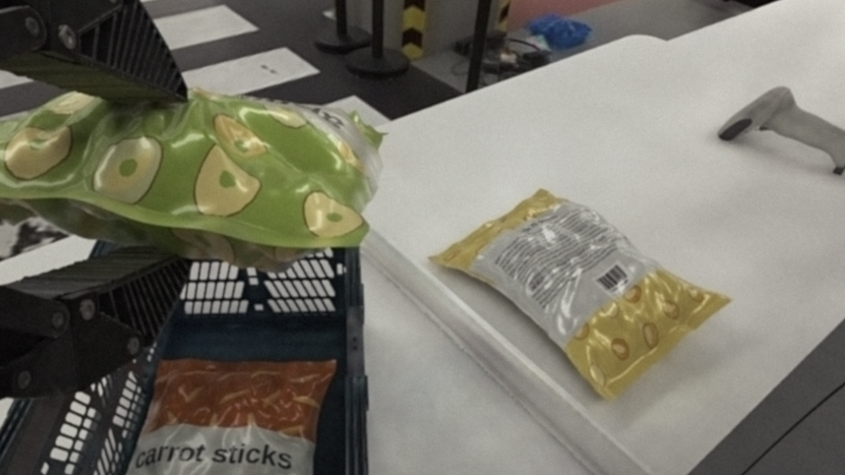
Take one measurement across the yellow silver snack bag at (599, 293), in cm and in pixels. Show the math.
True size: about 21.3 cm
Endpoints: (501, 216), (670, 350)
Apparent size = sqrt((670 - 501)^2 + (350 - 216)^2) = 216 px
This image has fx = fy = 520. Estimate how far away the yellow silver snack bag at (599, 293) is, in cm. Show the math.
Distance from the camera = focal length * true size / apparent size = 520 * 21.3 / 216 = 51.3 cm
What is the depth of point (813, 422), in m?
1.270
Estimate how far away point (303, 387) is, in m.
0.439
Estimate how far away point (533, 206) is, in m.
0.617
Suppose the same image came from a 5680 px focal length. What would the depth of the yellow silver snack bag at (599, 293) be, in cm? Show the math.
Distance from the camera = focal length * true size / apparent size = 5680 * 21.3 / 216 = 560.1 cm
